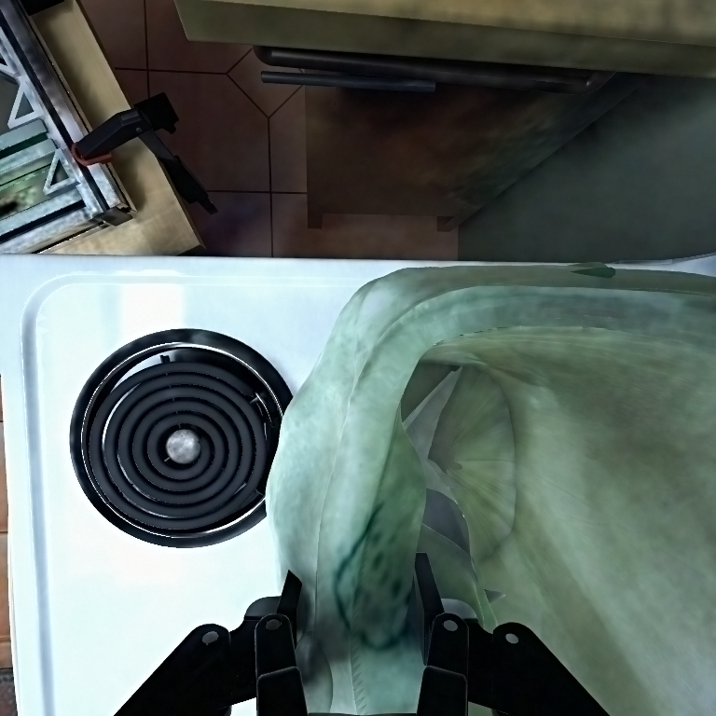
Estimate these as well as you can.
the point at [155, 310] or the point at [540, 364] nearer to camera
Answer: The point at [540, 364] is nearer.
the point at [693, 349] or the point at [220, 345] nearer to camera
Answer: The point at [693, 349] is nearer.
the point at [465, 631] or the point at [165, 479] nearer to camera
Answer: The point at [465, 631] is nearer.
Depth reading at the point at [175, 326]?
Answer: Around 12.4in.
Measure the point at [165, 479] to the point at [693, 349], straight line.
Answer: Just about 13.6in.
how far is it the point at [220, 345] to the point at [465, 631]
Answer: roughly 10.4in
